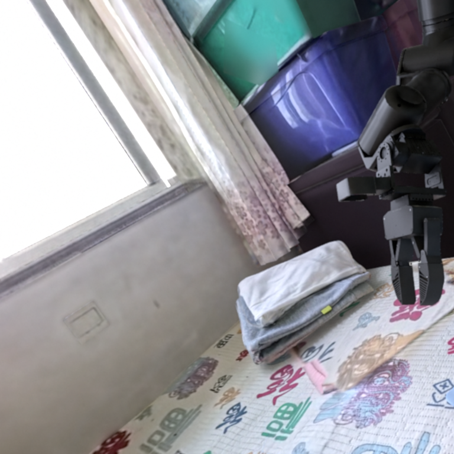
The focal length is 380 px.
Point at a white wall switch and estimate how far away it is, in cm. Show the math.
Location: (87, 326)
Opposite edges: (77, 309), (96, 335)
Size in pixels = sqrt((96 - 77)**2 + (335 - 309)**2) = 32 px
Actual size ~ 8.8 cm
Depth = focal length * actual size / size in pixels = 380 * 8.8 / 32 = 104.5 cm
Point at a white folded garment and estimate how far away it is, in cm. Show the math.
Location: (273, 300)
Opposite edges: (242, 309), (351, 254)
Size in pixels = sqrt((351 - 242)**2 + (309 - 254)**2) = 122 px
Actual size ~ 34.1 cm
Depth = focal length * actual size / size in pixels = 380 * 34.1 / 122 = 106.2 cm
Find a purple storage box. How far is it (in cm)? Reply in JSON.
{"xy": [335, 97], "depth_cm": 105.9}
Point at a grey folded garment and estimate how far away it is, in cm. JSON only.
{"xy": [281, 328], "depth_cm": 91.6}
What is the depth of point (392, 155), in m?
0.595
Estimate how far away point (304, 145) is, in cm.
118.0
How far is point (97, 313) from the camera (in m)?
1.060
